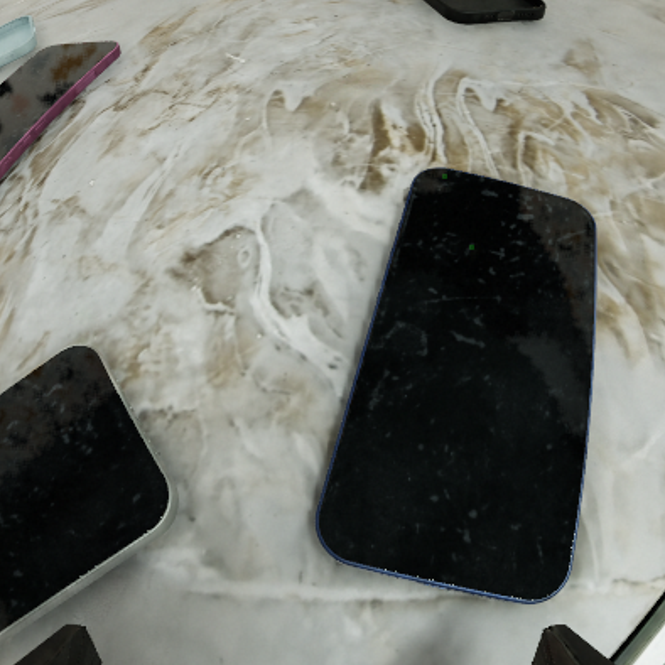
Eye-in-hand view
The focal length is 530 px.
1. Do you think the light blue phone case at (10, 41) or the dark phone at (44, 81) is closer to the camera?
the dark phone
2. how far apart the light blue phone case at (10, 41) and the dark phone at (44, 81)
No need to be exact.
approximately 13 cm
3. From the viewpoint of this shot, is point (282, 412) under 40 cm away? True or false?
true
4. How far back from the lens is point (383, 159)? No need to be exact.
approximately 21 cm
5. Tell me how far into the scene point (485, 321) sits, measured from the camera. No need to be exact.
approximately 16 cm
